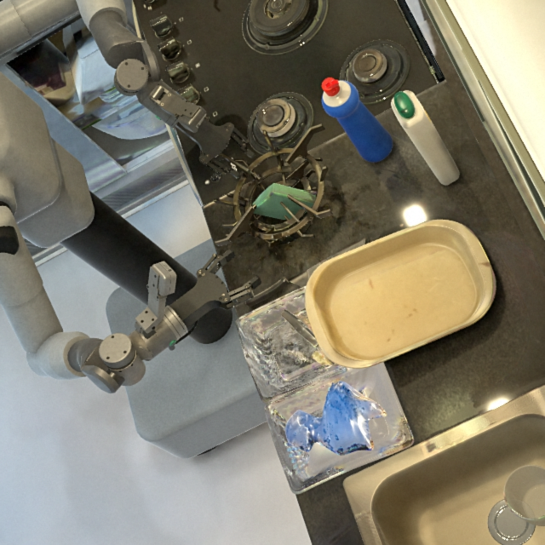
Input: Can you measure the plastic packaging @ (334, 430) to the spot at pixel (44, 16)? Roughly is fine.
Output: approx. 1.0 m
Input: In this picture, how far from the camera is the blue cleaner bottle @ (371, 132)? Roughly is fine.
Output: approx. 2.0 m
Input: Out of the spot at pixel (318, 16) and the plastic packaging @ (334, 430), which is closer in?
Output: the plastic packaging @ (334, 430)
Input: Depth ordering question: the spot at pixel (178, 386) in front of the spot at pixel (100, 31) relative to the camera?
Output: no
